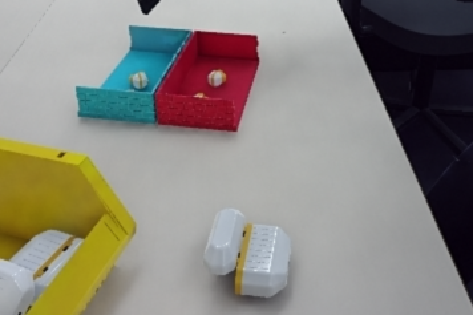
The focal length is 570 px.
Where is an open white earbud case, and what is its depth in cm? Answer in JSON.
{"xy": [261, 279], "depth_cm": 35.2}
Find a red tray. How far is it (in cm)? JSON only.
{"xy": [242, 64], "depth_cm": 63.8}
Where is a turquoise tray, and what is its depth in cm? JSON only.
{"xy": [112, 96], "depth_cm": 52.3}
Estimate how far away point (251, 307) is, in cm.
35.7
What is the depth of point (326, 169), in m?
0.48
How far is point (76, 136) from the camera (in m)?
0.51
